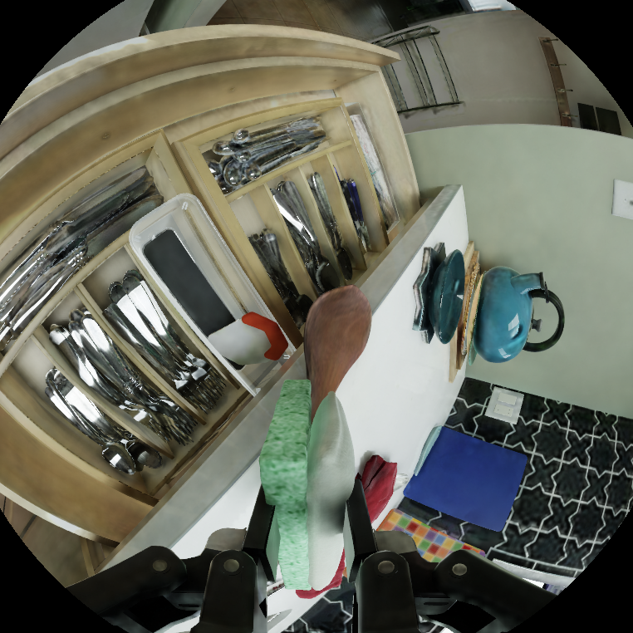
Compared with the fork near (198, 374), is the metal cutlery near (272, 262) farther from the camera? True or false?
true
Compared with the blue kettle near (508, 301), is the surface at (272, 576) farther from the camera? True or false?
false
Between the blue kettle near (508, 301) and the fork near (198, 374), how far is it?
51.3 cm
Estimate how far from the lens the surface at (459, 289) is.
34.5 cm
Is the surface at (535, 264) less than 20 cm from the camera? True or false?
false
